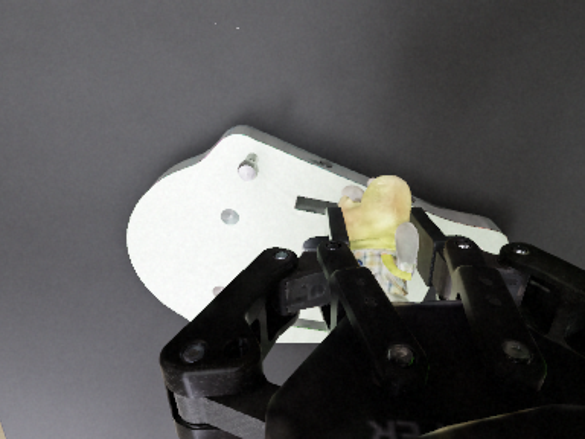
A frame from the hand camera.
What's the range from the camera to the spot at pixel 383,426?

approx. 2.6 inches

I want to know how far the spot at pixel 311,105 is from the camera.

approx. 9.0 inches

The spot at pixel 549,299 is how far from the camera?

approx. 4.5 inches

Check whether the distance from the camera to the spot at pixel 104,314 is below 6.5 inches. (yes/no)

no

Tell me how far into the scene the spot at pixel 197,153 sits, measured from the camera.

approx. 9.8 inches

